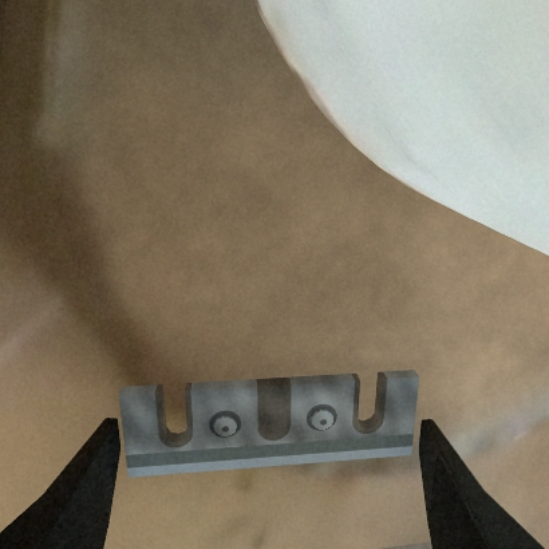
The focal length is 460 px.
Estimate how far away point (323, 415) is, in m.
0.132
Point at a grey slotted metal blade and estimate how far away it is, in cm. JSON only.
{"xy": [261, 423], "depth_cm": 13.3}
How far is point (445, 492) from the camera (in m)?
0.113
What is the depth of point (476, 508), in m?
0.100
